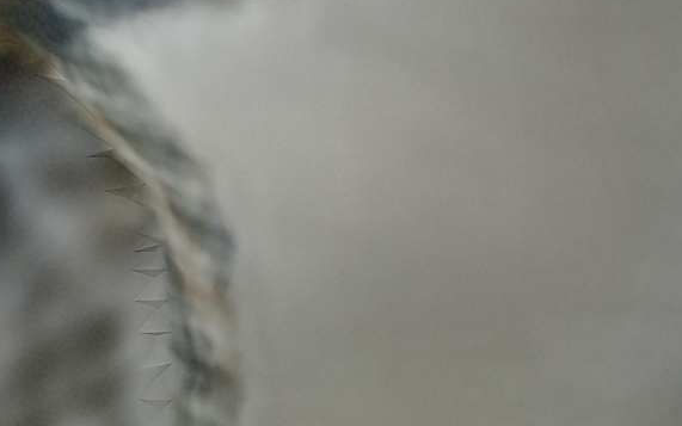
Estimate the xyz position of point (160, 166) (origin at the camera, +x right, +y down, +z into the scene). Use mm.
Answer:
(-14, -4, 88)

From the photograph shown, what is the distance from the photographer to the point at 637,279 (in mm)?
76

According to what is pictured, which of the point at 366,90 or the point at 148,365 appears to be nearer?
the point at 366,90

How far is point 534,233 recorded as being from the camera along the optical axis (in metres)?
0.078

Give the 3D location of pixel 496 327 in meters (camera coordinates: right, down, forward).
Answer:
(0.011, 0.008, 0.082)

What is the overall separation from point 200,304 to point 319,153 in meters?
0.021

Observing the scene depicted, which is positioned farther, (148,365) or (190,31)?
(148,365)

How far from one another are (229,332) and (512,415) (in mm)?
25

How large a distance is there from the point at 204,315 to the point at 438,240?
0.024 m

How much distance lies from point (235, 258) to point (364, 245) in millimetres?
12

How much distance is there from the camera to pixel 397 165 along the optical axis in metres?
0.079

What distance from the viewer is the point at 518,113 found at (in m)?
0.073

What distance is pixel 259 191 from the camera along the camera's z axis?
0.275ft

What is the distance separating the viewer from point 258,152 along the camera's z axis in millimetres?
82

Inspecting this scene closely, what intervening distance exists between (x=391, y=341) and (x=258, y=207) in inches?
0.58

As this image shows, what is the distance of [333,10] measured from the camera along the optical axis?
2.90 inches

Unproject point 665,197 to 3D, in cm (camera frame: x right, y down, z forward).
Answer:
(2.1, -0.1, 7.2)

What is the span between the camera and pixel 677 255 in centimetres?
7.5

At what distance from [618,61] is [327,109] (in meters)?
0.021

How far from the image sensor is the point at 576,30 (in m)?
0.068
